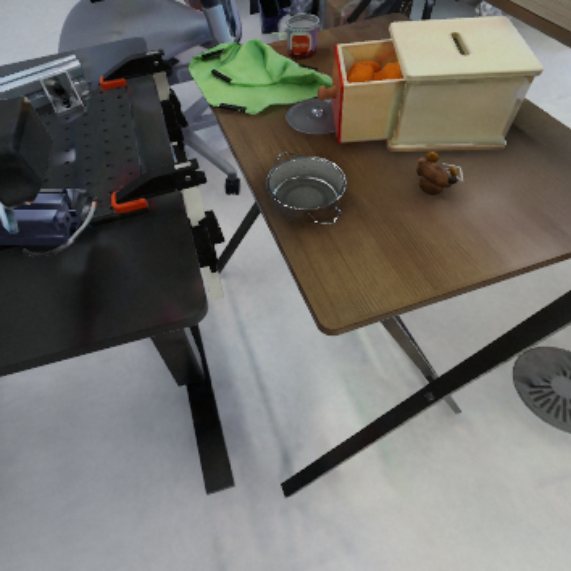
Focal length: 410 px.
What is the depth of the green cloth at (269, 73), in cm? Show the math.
Real span ≈ 21.3 cm
Opposite edges: (197, 84), (316, 67)
Span in pixels = sqrt((316 - 197)^2 + (84 - 67)^2) = 120 px
Distance from the camera = focal length * real span / span in pixels = 410 * 21.3 / 120 = 72.8 cm
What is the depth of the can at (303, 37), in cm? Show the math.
Real span ≈ 8.3 cm
Opposite edges: (303, 13), (303, 59)
Span in pixels = 59 - 13 = 46 px
Distance from the camera = focal length * real span / span in pixels = 410 * 8.3 / 46 = 74.0 cm
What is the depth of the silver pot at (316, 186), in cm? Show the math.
Real span ≈ 9.5 cm
Opposite edges: (266, 182), (341, 195)
Span in pixels = sqrt((341 - 266)^2 + (195 - 182)^2) = 76 px
Distance from the camera = focal length * real span / span in pixels = 410 * 9.5 / 76 = 51.2 cm
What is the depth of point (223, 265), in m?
1.32
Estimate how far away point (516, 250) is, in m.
0.46
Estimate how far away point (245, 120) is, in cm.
66.1
